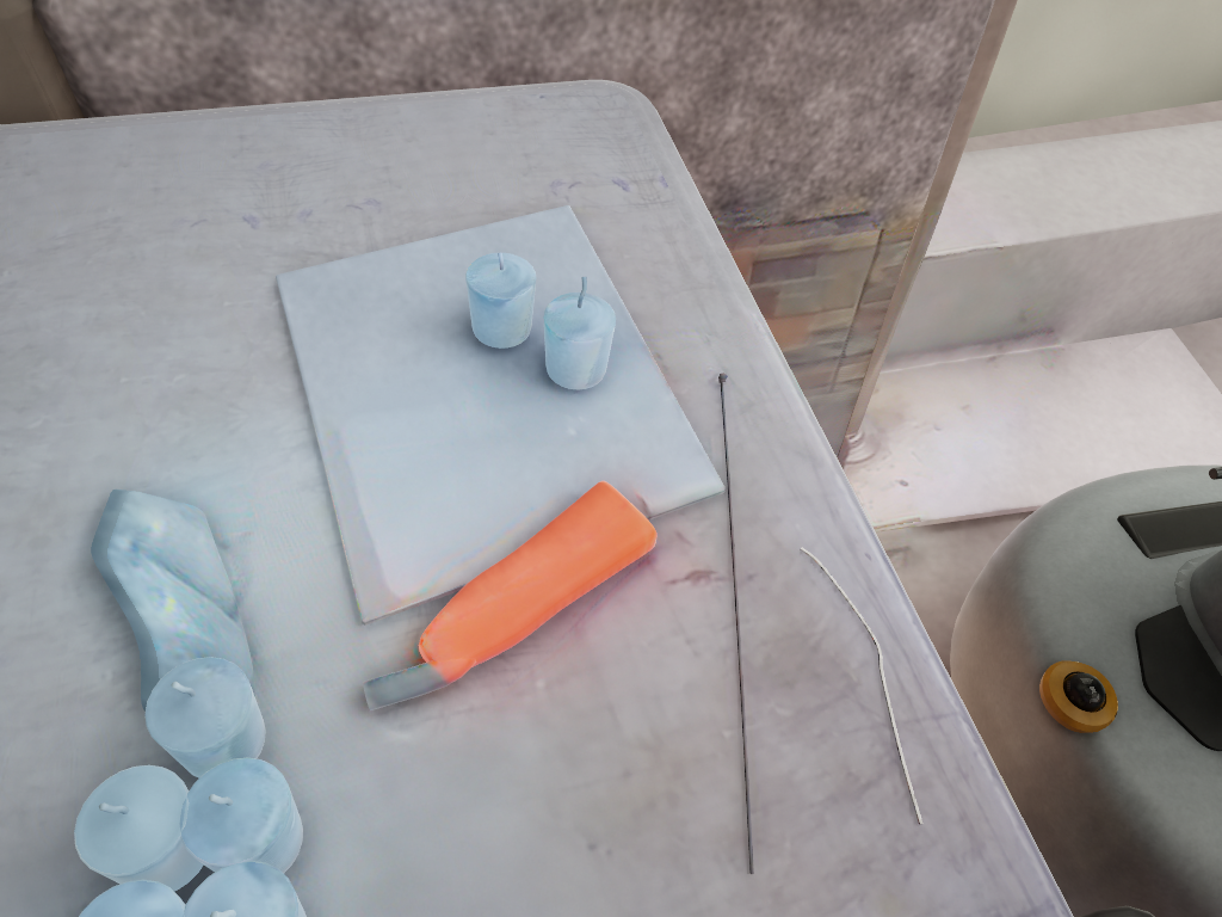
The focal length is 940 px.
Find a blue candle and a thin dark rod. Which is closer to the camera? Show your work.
Blue candle: at (252, 789), depth ≈ 33.6 cm
Thin dark rod: at (723, 376), depth ≈ 53.1 cm
Depths: 33.6 < 53.1
Closer to the camera: blue candle
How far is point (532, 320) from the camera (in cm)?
54.8
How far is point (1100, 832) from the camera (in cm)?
88.8
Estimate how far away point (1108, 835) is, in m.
0.882
